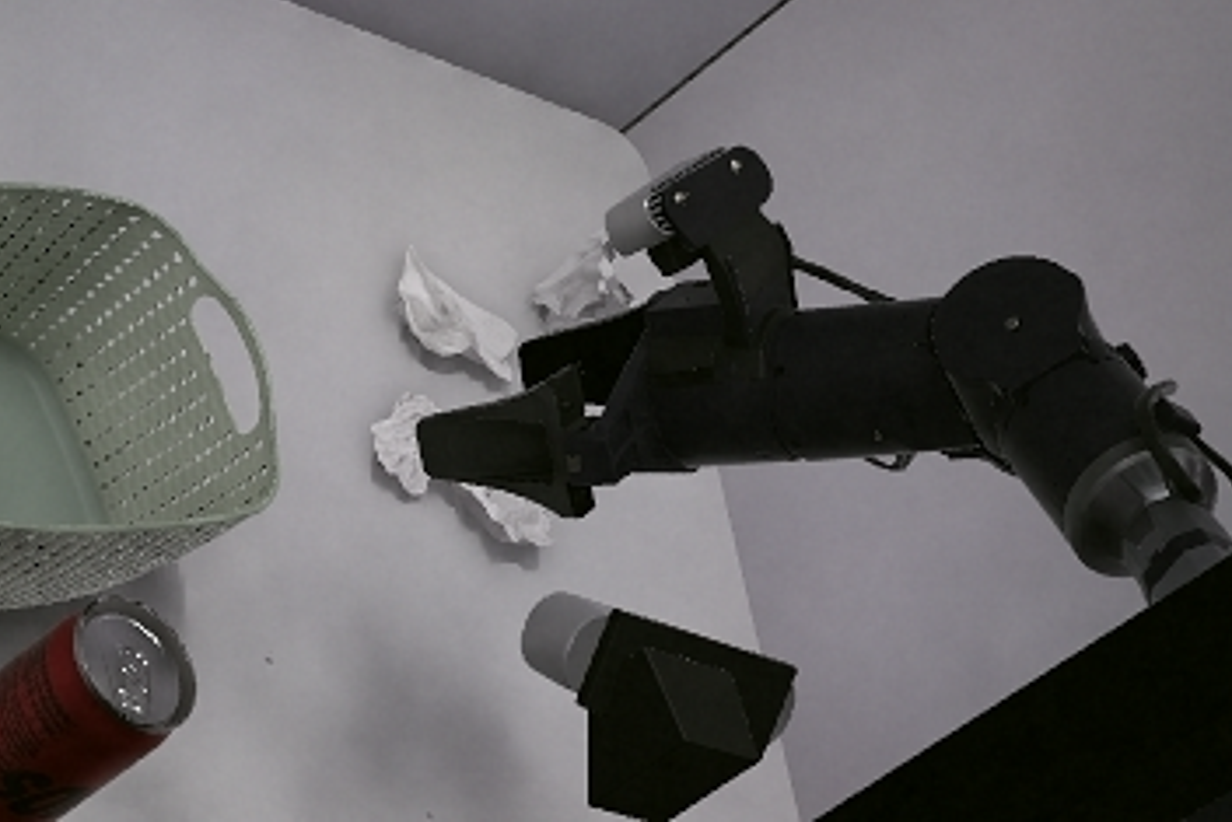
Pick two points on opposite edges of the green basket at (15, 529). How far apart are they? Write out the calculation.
Real span ~ 16.4 cm
Edges: (35, 182), (69, 598)
Span in pixels = sqrt((69 - 35)**2 + (598 - 182)**2) = 417 px
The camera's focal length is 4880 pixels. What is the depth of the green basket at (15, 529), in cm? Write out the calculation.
Distance from the camera = focal length * real span / span in pixels = 4880 * 16.4 / 417 = 191.9 cm
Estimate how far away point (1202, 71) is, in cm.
213.0
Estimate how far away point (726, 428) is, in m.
1.83
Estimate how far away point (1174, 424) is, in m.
1.72
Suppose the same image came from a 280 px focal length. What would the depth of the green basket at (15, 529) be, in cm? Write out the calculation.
Distance from the camera = focal length * real span / span in pixels = 280 * 16.4 / 417 = 11.0 cm
